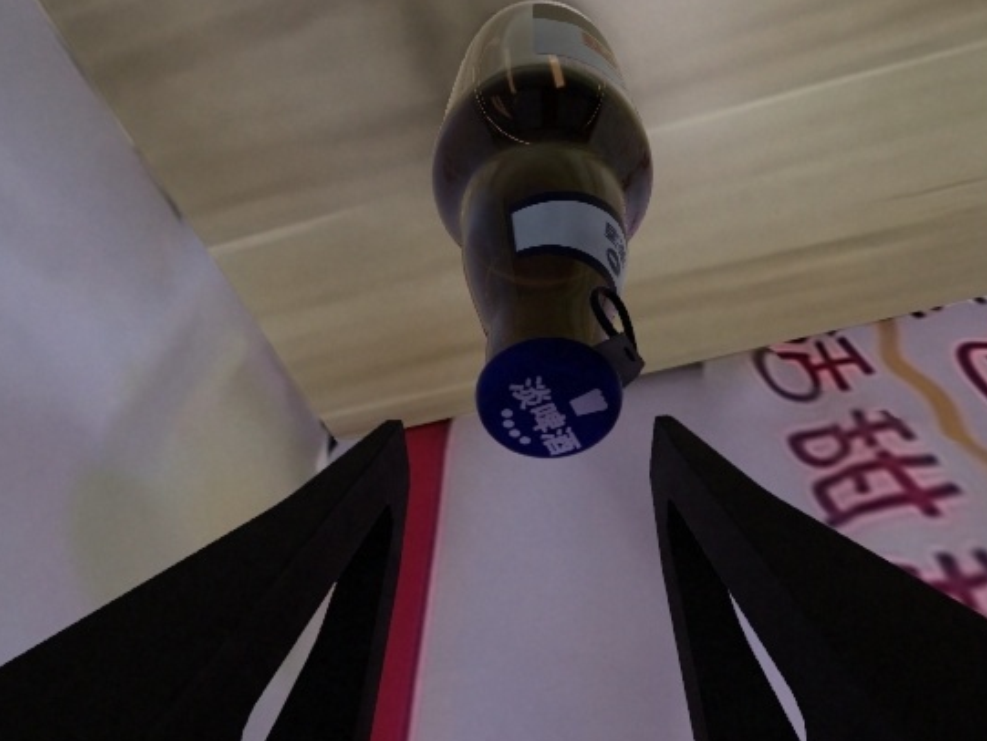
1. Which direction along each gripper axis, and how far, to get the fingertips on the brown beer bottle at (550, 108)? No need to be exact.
1 centimeter to the right, then 4 centimeters up, then 9 centimeters forward
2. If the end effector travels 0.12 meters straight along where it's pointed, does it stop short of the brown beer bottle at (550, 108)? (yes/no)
No
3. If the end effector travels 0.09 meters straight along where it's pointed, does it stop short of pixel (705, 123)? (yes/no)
Yes
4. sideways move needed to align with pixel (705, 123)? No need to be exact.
9 centimeters to the right
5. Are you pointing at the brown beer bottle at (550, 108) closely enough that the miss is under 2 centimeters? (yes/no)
No
